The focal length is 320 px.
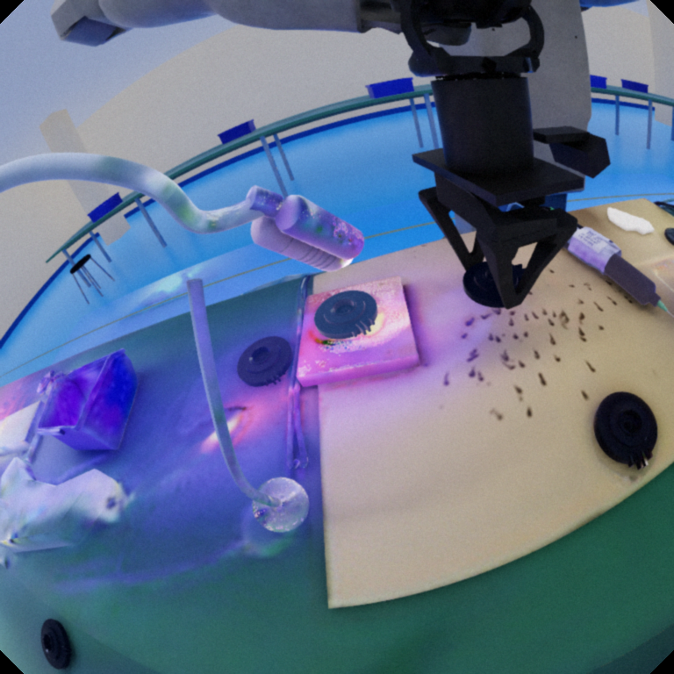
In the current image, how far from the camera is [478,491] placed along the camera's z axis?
0.502ft

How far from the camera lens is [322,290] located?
0.326 m

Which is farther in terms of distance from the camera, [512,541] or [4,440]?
[4,440]

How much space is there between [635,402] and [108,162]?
310 mm

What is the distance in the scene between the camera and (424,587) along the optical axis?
0.410ft

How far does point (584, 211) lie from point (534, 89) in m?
0.176

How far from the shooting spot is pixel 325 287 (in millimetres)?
329

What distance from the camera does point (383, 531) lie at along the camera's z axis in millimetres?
154

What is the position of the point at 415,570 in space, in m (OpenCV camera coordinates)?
(0.042, 0.124, 0.133)

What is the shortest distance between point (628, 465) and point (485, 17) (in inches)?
10.49

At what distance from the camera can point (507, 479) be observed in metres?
0.152

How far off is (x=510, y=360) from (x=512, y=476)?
0.087 m

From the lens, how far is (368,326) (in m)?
0.240

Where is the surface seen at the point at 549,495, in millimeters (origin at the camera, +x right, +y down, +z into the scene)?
(120, 90, 135)

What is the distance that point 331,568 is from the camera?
0.146m

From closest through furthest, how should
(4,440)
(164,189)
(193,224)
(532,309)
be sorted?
(164,189) < (193,224) < (532,309) < (4,440)

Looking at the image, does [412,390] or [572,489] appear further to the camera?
[412,390]

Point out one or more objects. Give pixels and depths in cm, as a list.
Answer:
- black disc [630,428]: 13.3 cm
- purple box [96,405]: 24.4 cm
- cable [290,460]: 19.5 cm
- dark disc [339,307]: 27.0 cm
- pink block [368,350]: 23.4 cm
- lamp [316,245]: 15.6 cm
